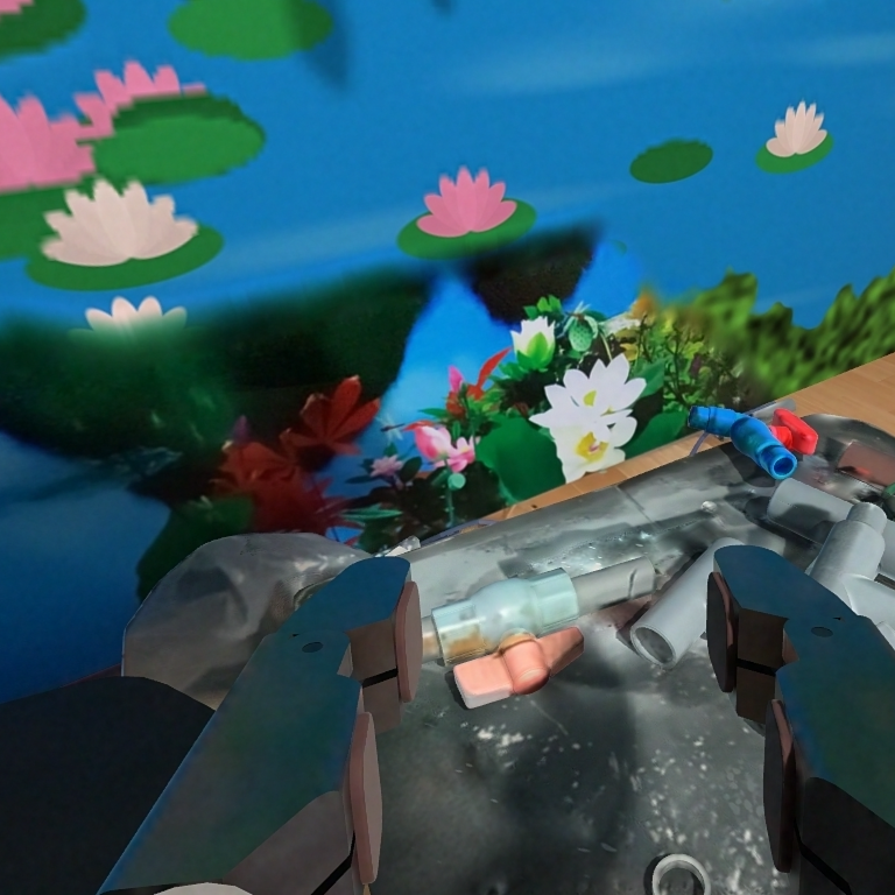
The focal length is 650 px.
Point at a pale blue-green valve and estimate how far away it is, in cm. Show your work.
Pixel: (459, 626)
Edge pixels: (528, 577), (552, 675)
Apparent size = √((552 - 528)² + (675 - 577)²) = 101 px
Physical size ≈ 5.2 cm
Depth = focal length × physical size / apparent size = 650 × 5.2 / 101 = 33.5 cm
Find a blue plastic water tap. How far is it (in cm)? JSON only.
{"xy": [723, 422], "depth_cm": 47.5}
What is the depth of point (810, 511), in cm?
37.4
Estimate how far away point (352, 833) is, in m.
0.12
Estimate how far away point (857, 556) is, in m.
0.31
